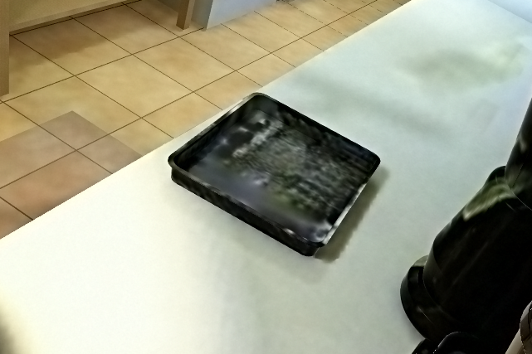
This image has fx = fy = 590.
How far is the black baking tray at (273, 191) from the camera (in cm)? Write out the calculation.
Actual size: about 24.8 cm
Edges: (205, 128), (349, 210)
Size in the image = sqrt((349 - 205)^2 + (210 - 128)^2) = 166 px
Distance from the camera = focal length * actual size / size in the image = 590 * 24.8 / 166 = 88.1 cm
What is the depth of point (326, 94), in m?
1.15
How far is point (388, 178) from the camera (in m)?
1.01
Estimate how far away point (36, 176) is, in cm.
202.2
